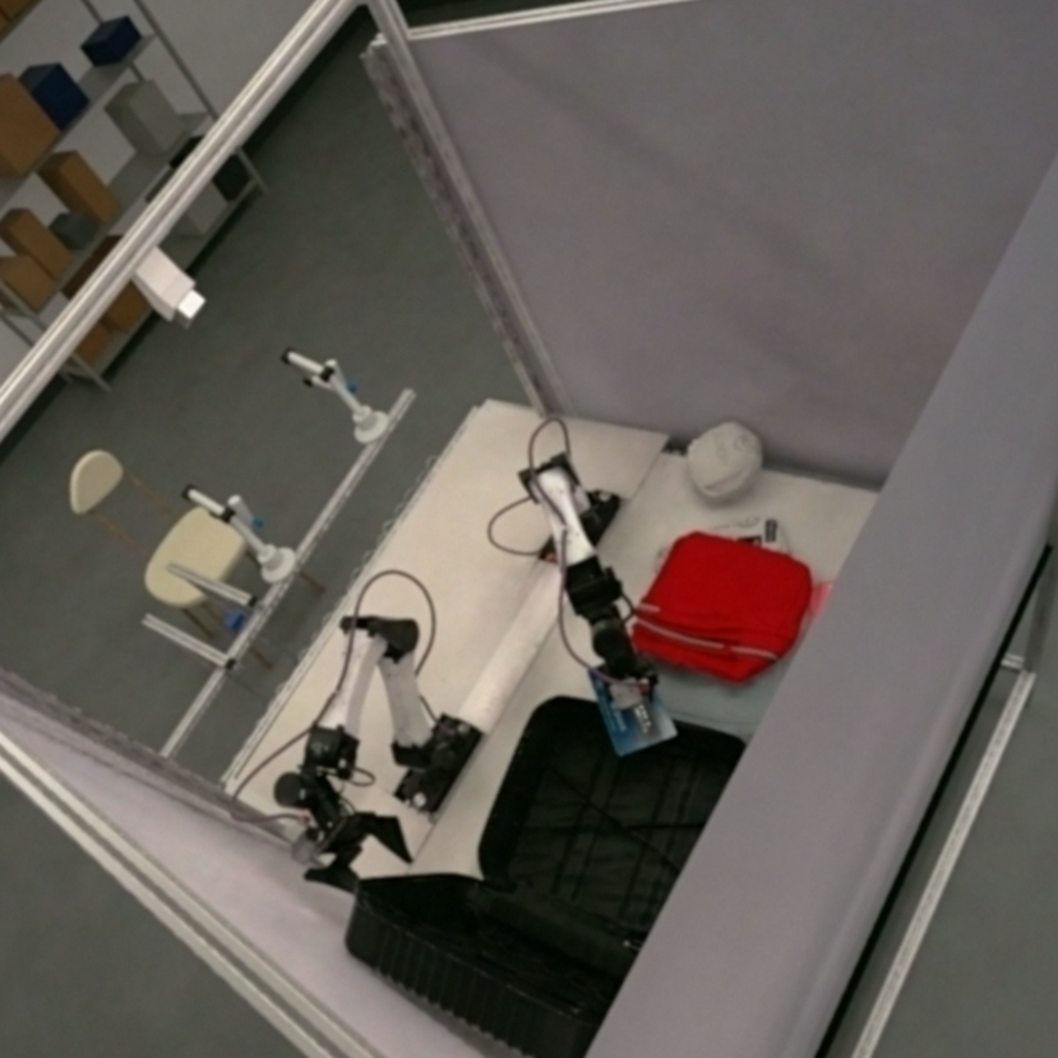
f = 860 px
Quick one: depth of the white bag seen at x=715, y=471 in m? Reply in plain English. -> Its depth is about 1.76 metres.
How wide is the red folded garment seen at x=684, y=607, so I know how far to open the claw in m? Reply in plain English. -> 0.29 metres, roughly.
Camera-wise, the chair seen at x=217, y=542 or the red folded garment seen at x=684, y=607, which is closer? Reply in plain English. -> Pretty sure it's the red folded garment.
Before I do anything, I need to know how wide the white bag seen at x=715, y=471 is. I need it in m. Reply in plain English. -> It's about 0.14 metres across.
